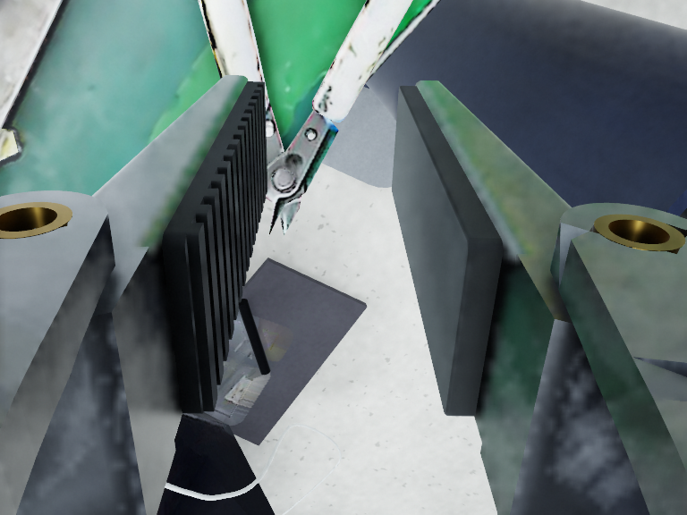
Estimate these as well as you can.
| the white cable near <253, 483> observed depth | 68.6 cm. |
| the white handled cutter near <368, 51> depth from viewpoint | 19.5 cm. |
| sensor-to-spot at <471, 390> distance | 6.1 cm. |
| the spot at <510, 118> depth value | 36.8 cm. |
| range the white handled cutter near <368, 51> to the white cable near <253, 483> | 59.4 cm. |
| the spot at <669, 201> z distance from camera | 24.6 cm. |
